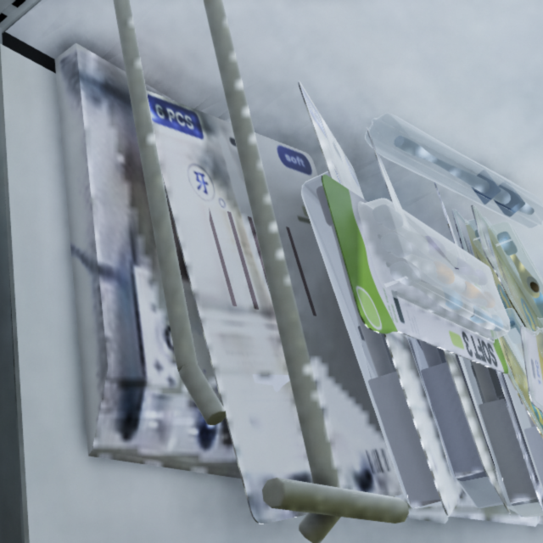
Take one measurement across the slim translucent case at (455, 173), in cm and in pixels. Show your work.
Actual size ≈ 2.8 cm
Edge pixels: (447, 188), (466, 156)
Size in pixels = sqrt((466 - 447)^2 + (188 - 156)^2) = 37 px
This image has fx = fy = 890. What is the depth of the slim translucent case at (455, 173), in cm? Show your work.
Depth = focal length * actual size / size in pixels = 890 * 2.8 / 37 = 67.4 cm
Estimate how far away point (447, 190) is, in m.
0.706
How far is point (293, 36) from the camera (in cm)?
52.0
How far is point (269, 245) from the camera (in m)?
0.182
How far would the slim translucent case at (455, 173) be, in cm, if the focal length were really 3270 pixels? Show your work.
Depth = focal length * actual size / size in pixels = 3270 * 2.8 / 37 = 247.5 cm
